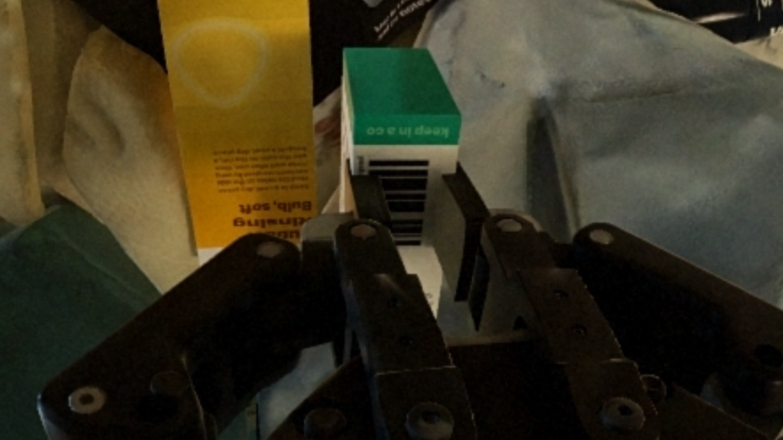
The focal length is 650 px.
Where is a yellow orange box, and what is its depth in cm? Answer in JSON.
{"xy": [241, 20], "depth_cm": 20.5}
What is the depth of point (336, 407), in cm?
8.7
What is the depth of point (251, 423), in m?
0.45
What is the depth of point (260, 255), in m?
0.12
